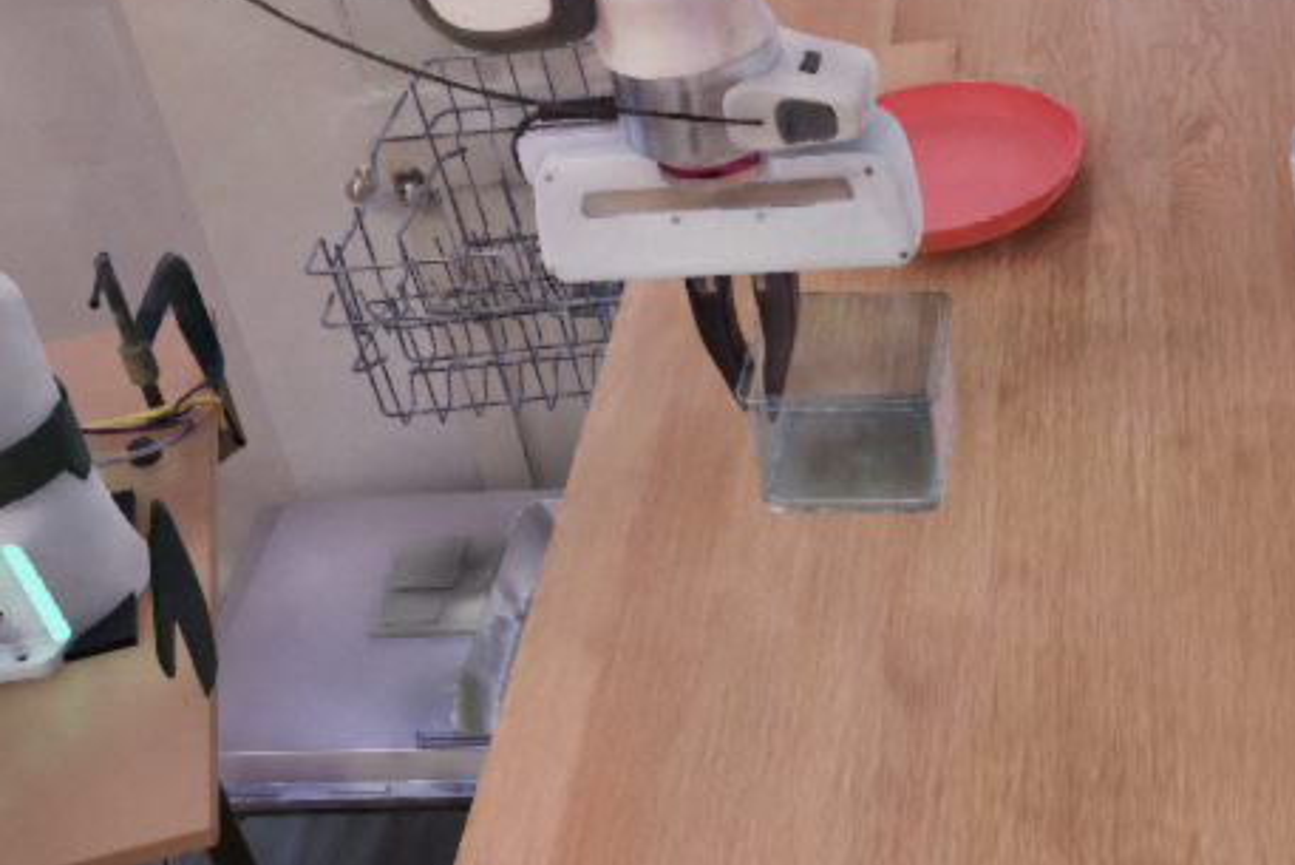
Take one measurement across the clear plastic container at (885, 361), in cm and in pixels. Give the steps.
Actual span ≈ 12.7 cm
Edge pixels: (847, 292), (847, 512)
Span in the image = 512 - 292 = 220 px
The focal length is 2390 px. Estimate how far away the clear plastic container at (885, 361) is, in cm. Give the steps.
Depth = focal length × actual span / span in the image = 2390 × 12.7 / 220 = 138.0 cm
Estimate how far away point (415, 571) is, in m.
2.364
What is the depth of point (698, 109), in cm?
115.9
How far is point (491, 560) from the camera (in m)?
2.373
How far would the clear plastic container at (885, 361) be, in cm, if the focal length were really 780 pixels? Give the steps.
Depth = focal length × actual span / span in the image = 780 × 12.7 / 220 = 45.0 cm
